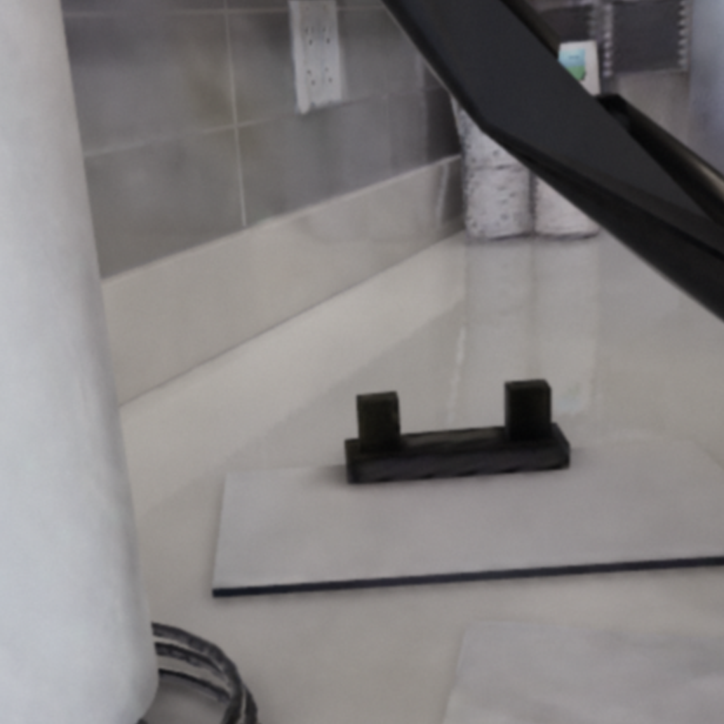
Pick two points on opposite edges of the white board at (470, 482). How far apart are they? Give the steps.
Actual size ≈ 30.3 cm
Edges: (223, 498), (720, 467)
Apparent size = √((720 - 223)² + (498 - 467)²) = 498 px
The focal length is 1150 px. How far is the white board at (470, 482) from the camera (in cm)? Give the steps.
Depth = focal length · actual size / apparent size = 1150 · 30.3 / 498 = 70.0 cm
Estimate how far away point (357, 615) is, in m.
0.570
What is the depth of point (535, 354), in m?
1.002
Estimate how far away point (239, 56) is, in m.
1.117
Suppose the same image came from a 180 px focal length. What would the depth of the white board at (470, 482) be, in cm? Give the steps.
Depth = focal length · actual size / apparent size = 180 · 30.3 / 498 = 11.0 cm
